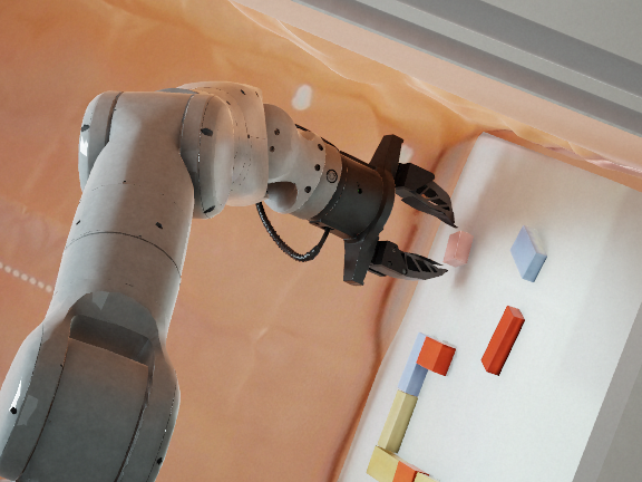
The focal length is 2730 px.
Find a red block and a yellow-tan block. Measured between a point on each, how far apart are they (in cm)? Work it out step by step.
Red block: at (433, 360), depth ≈ 258.5 cm
Yellow-tan block: at (399, 429), depth ≈ 263.7 cm
Difference in the image plane ≈ 7.5 cm
Depth difference = 263.7 - 258.5 = 5.2 cm
Straight-line distance = √(difference in the image plane² + depth difference²) = √(7.5² + 5.2²) = 9.1 cm
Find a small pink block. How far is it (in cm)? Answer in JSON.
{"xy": [457, 242], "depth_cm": 264.1}
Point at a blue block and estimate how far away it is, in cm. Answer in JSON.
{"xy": [417, 374], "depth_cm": 263.7}
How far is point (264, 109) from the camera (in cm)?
247.5
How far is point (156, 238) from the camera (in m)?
2.079
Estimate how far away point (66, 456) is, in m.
1.959
